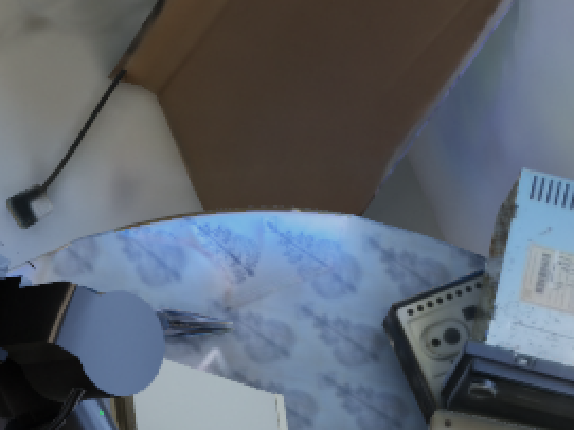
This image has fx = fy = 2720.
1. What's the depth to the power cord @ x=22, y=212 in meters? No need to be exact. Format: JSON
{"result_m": 2.7}
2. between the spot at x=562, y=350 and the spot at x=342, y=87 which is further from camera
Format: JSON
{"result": "spot at x=342, y=87"}
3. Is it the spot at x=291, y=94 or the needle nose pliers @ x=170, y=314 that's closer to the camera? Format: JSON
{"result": "needle nose pliers @ x=170, y=314"}
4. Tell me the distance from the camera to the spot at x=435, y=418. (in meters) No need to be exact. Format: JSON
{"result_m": 1.9}
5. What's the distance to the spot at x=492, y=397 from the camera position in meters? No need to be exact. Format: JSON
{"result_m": 1.8}
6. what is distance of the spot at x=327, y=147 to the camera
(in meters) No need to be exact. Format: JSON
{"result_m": 2.5}
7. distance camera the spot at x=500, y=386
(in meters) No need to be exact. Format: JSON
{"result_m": 1.8}
